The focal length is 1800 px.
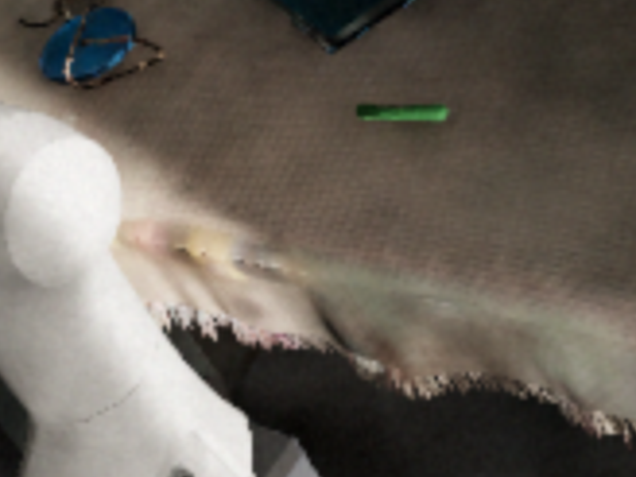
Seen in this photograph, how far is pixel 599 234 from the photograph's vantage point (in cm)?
139.9

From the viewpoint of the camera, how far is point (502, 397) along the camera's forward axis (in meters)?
2.316

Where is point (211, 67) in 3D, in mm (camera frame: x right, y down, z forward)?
(-103, -165, 1733)

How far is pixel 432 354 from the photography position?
1495 millimetres

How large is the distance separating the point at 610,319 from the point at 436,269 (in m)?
0.161

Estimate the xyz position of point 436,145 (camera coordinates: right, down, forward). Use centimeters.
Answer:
(10.1, -7.9, 153.8)

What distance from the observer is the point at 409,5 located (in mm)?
1682

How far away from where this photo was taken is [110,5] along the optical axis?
1.872 meters

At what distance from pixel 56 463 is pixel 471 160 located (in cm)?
44.8

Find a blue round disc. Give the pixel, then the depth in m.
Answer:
(98,60), 1.798 m

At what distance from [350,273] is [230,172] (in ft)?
0.632

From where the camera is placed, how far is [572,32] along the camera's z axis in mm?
1570

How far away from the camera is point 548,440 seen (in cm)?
224.3

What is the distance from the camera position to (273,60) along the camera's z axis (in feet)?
5.592
